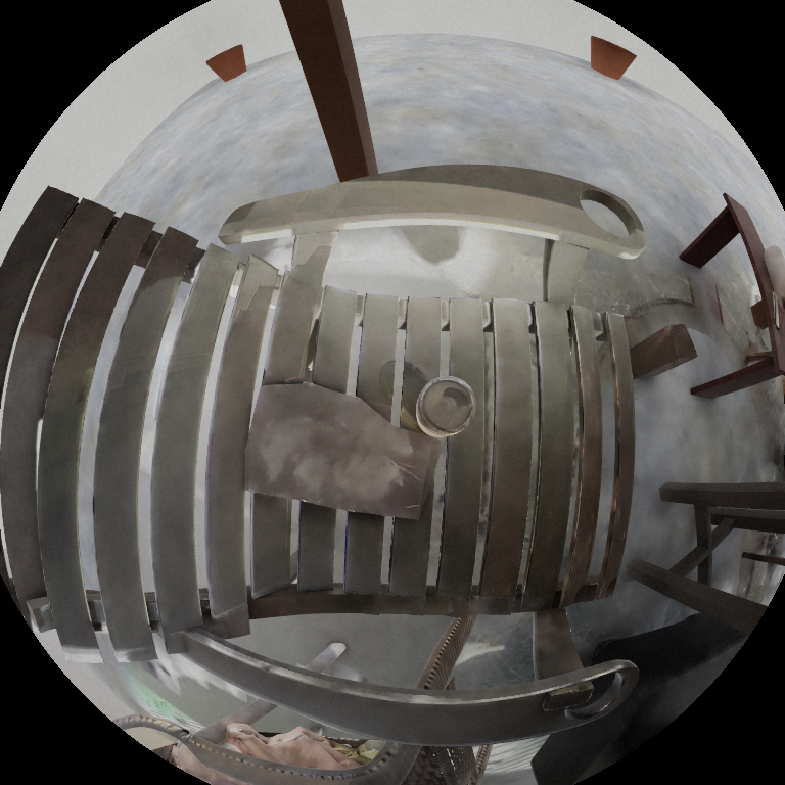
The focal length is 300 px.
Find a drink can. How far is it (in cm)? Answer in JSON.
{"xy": [448, 406], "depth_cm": 27.8}
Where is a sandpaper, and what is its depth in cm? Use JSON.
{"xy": [336, 454], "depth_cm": 34.9}
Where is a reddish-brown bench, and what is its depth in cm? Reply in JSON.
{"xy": [716, 387], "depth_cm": 52.1}
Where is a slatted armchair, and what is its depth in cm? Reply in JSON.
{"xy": [446, 190], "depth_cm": 24.0}
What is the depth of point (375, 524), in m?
0.35
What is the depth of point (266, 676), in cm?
16.2
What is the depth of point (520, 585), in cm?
34.0
